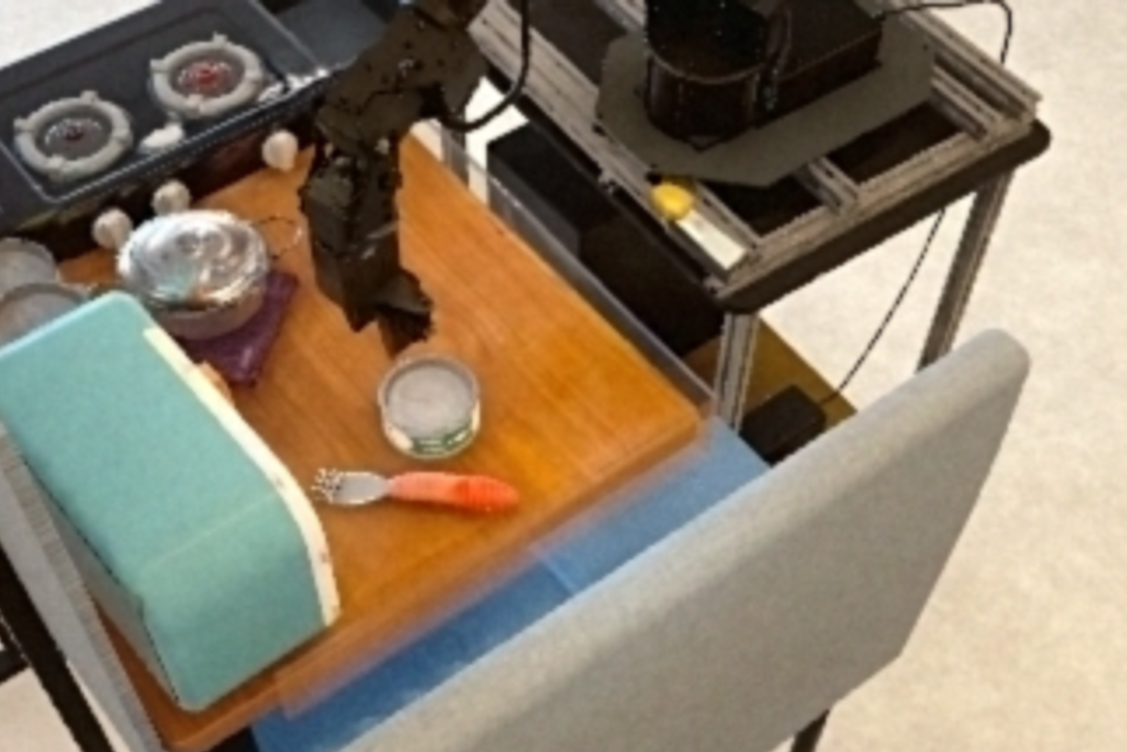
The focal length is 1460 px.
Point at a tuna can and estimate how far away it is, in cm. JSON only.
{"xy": [442, 424], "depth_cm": 95.7}
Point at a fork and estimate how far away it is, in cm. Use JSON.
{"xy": [477, 487], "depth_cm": 93.4}
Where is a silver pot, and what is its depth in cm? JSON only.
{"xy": [166, 320], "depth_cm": 99.7}
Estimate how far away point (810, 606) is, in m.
0.929
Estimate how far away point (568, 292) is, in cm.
105.9
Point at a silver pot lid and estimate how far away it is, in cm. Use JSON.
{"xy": [176, 278], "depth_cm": 98.1}
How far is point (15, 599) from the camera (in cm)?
96.8
